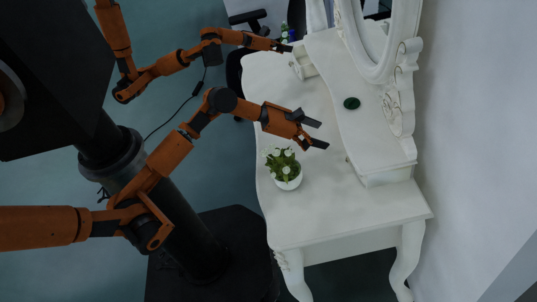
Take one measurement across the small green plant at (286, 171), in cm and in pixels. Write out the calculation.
Real size ~ 15.5 cm
Edges: (271, 143), (295, 188)
Apparent size = sqrt((295 - 271)**2 + (188 - 143)**2) = 51 px
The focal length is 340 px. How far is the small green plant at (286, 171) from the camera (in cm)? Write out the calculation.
Depth = focal length * real size / apparent size = 340 * 15.5 / 51 = 103.3 cm
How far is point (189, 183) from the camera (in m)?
2.15
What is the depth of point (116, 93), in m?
1.03
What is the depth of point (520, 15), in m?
0.48
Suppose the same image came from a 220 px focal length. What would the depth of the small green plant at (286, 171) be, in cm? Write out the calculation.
Depth = focal length * real size / apparent size = 220 * 15.5 / 51 = 66.9 cm
